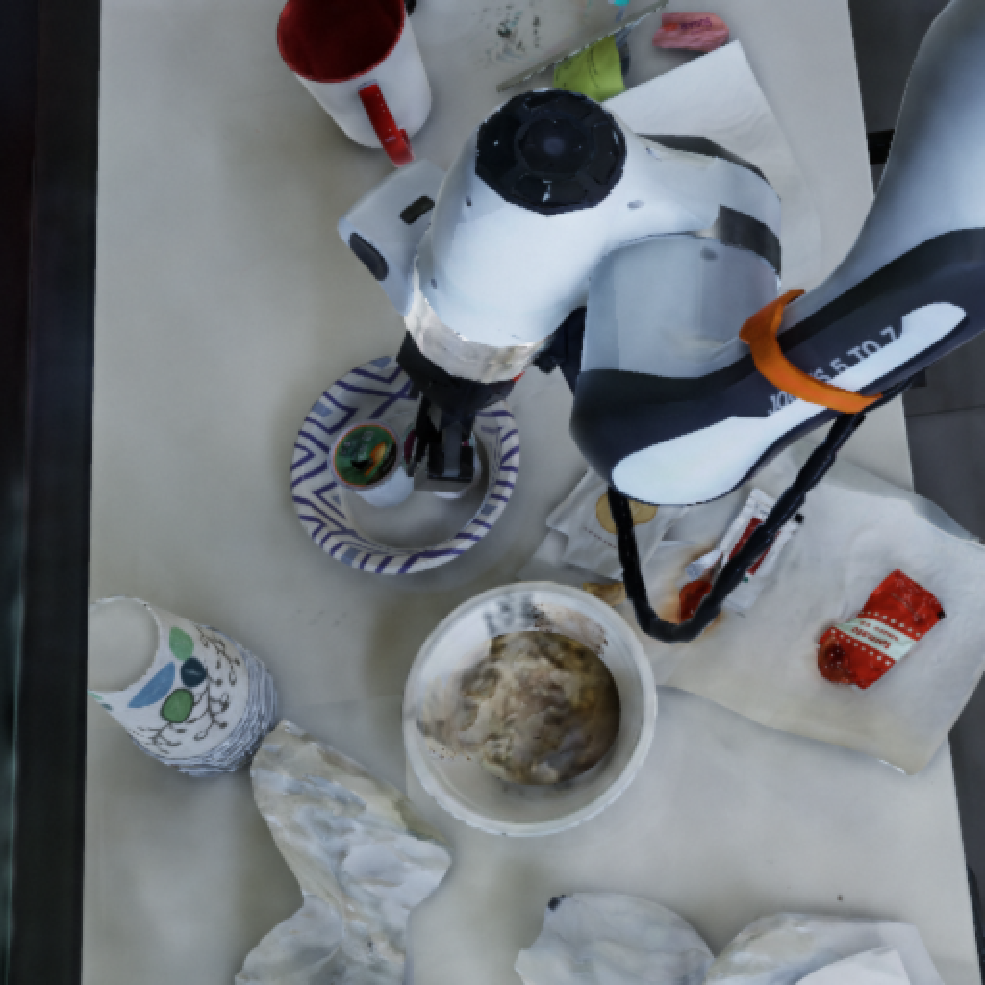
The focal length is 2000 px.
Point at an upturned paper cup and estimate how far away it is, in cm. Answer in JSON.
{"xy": [149, 672], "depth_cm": 113.5}
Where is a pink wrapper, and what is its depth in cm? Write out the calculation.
Position in the image: (699, 27)
Opposite edges: (656, 31), (729, 31)
Span in pixels = 729 − 656 = 73 px
Physical span ≈ 5.3 cm
Depth = focal length × physical span / span in pixels = 2000 × 5.3 / 73 = 145.2 cm
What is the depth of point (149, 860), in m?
1.270
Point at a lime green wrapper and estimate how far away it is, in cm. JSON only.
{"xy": [608, 70], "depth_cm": 136.0}
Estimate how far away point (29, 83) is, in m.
0.677
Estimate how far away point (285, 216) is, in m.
1.411
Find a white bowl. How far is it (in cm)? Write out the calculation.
Position in the image: (635, 683)
Opposite edges: (400, 708), (657, 708)
Span in pixels = 657 − 400 = 257 px
Physical span ≈ 15.6 cm
Depth = focal length × physical span / span in pixels = 2000 × 15.6 / 257 = 121.4 cm
